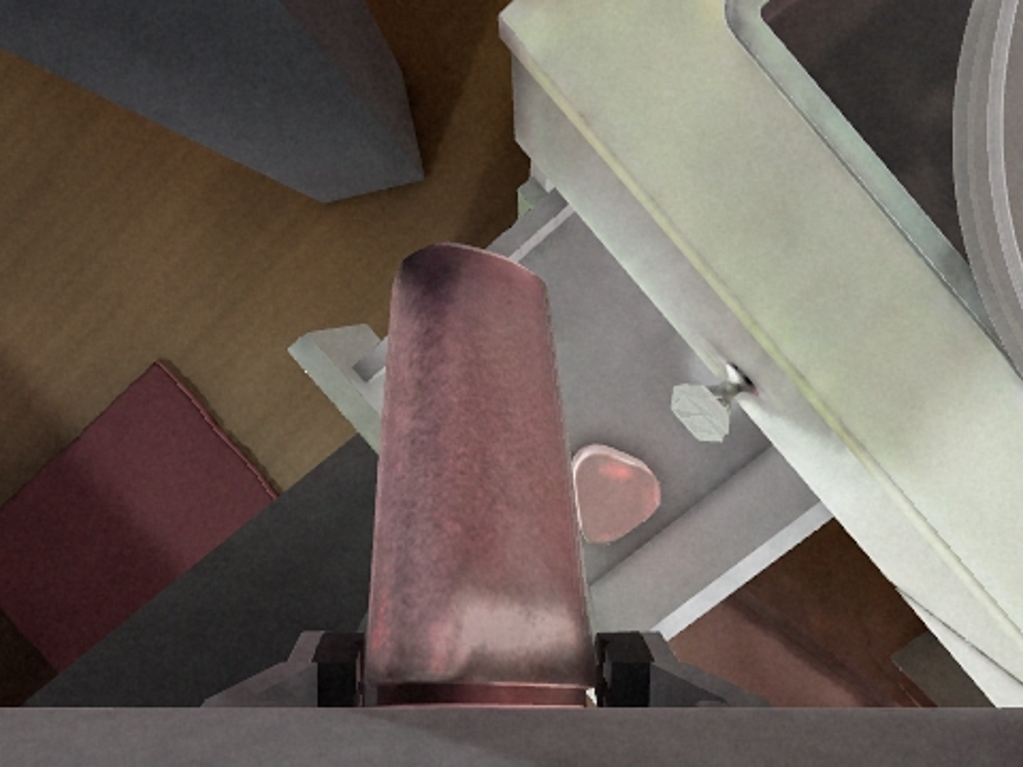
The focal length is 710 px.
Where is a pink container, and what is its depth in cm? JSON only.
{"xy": [508, 557], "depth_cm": 15.6}
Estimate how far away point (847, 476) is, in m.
0.246
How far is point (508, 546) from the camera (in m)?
0.157
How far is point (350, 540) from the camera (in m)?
0.427
